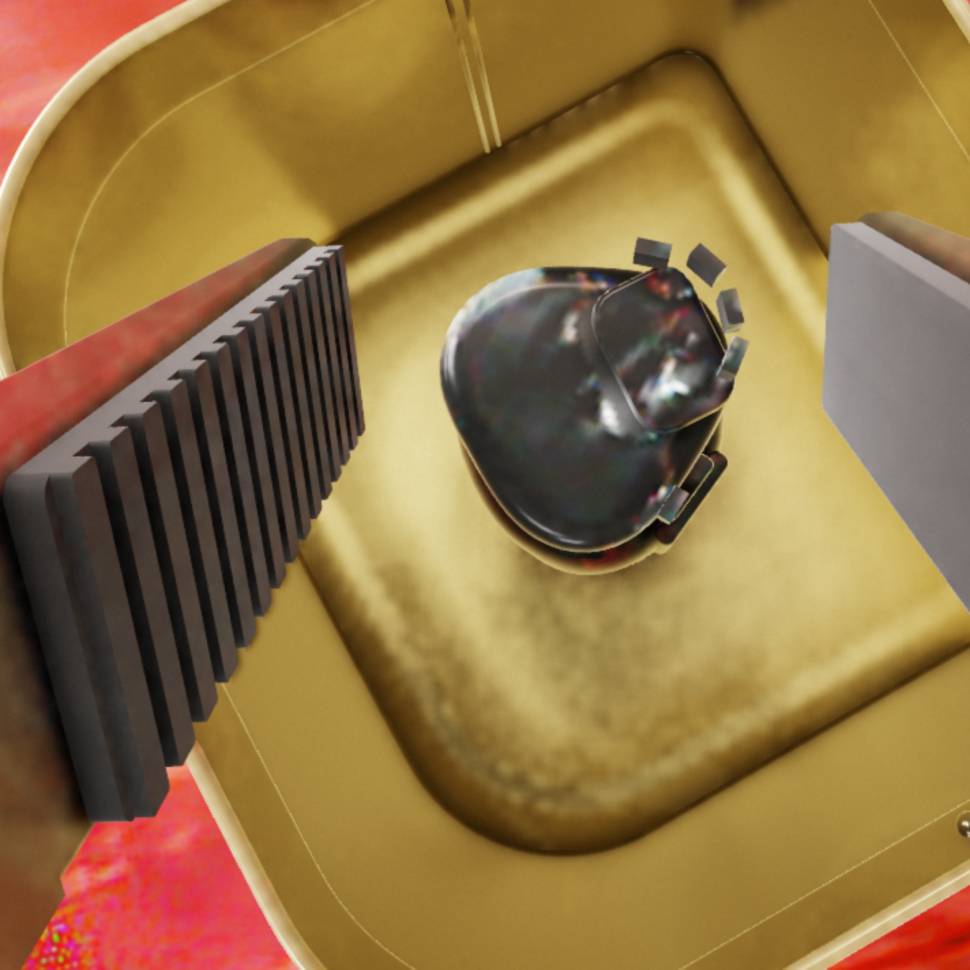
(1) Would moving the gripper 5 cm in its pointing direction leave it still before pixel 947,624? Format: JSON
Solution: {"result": true}
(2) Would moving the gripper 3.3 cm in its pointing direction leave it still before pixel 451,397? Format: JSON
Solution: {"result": false}
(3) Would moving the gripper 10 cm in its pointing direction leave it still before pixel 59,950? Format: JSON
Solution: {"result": false}
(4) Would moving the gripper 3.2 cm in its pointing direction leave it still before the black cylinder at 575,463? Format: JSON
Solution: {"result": false}
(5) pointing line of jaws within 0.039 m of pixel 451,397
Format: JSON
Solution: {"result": true}
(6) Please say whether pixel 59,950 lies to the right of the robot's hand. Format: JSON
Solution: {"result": false}
